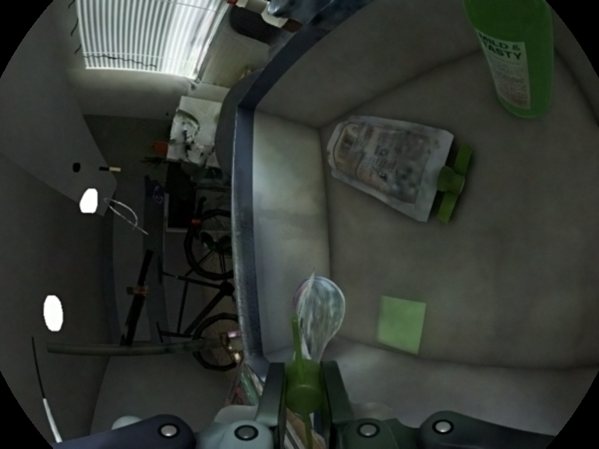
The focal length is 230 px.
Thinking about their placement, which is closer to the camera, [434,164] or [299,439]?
[434,164]

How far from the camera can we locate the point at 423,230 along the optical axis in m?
0.176

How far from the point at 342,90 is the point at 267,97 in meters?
0.079

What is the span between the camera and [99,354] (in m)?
0.383

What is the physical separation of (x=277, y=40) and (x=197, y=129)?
0.810 meters

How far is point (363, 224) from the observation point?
22.9 centimetres

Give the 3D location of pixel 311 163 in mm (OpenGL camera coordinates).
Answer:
(15, 74, -270)

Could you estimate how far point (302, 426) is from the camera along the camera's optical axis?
366mm

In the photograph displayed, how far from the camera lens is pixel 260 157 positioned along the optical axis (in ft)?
0.761

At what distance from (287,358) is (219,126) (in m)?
0.682

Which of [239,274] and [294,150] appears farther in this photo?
[294,150]

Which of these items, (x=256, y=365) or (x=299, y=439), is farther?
(x=299, y=439)

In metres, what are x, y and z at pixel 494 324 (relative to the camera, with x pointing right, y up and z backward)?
(0.146, -0.075, -0.117)

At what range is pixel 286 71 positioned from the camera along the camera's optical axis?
0.180 m

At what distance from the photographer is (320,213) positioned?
267mm

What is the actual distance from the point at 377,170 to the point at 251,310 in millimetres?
174

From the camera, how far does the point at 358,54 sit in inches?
6.20
